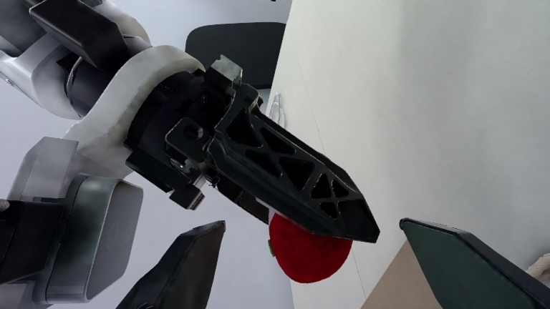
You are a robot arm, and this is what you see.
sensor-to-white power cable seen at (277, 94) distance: 66.6 cm.
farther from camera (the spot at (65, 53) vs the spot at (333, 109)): The spot at (333, 109).
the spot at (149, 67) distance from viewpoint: 8.3 cm.
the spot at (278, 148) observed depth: 8.2 cm.
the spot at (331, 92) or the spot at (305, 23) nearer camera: The spot at (331, 92).
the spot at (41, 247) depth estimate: 6.5 cm.
